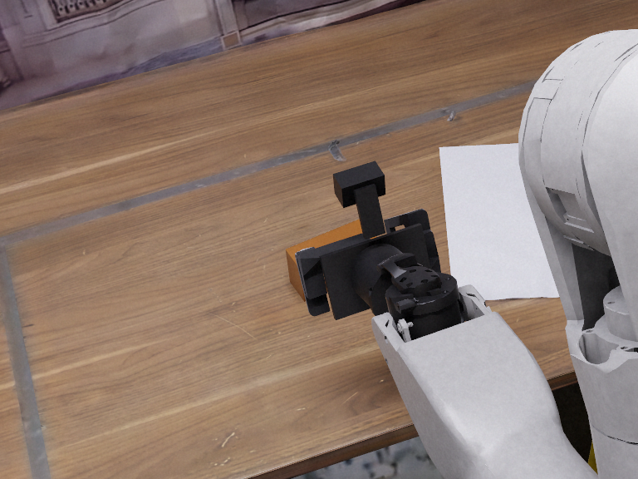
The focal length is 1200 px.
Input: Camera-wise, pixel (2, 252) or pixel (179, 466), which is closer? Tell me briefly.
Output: Going with pixel (179, 466).
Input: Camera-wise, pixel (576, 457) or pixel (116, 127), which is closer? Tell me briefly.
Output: Going with pixel (576, 457).
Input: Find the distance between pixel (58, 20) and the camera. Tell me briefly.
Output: About 1.64 m.
